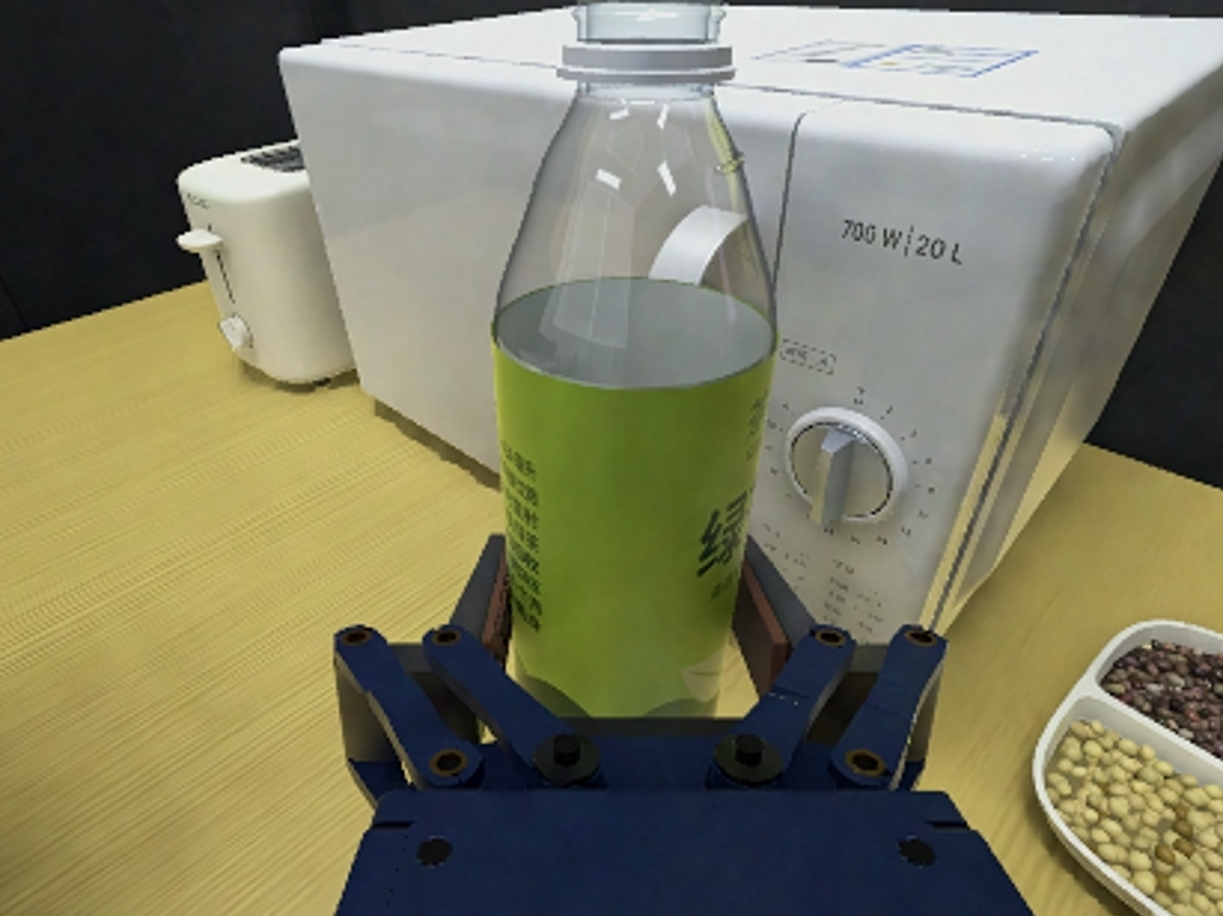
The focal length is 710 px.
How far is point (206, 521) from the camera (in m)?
0.46
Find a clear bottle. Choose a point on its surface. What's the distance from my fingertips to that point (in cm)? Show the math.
Where the fingertips would meet: pixel (619, 562), depth ≈ 21.2 cm
Clear bottle: pixel (638, 400), depth ≈ 13.2 cm
Ahead = object depth − fingertip depth = 13.2 − 21.2 = -8.0 cm
Right of the fingertips ≈ -0.1 cm
Down from the fingertips ≈ -4.1 cm
Straight-line distance = √(ahead² + right² + down²) = √((-8.0)² + (-0.1)² + (-4.1)²) = 9.0 cm
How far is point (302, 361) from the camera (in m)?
0.57
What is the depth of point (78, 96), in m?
0.91
